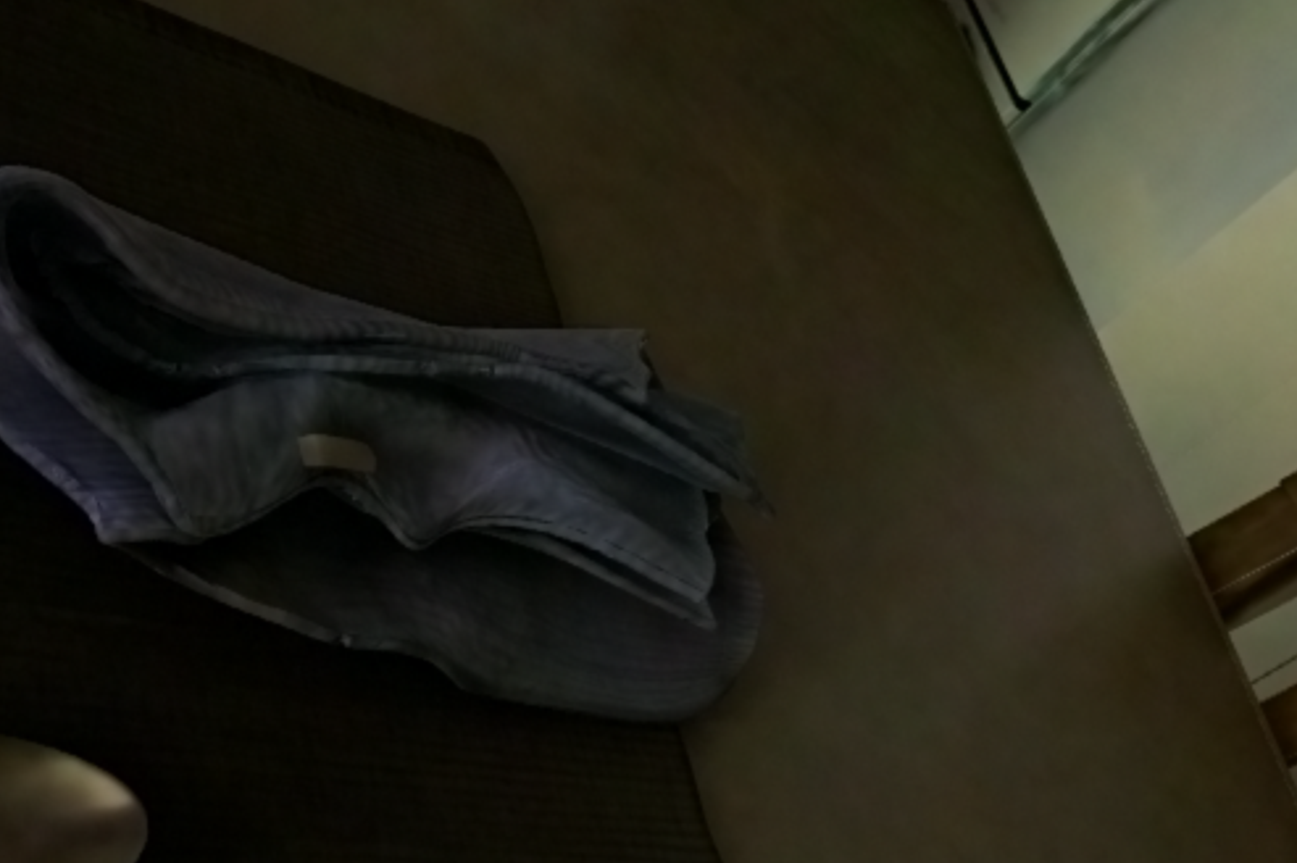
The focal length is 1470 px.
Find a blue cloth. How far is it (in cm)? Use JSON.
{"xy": [227, 461], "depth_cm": 21.5}
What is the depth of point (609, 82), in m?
0.48
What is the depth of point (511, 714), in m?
0.29
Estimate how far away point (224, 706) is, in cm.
24.6
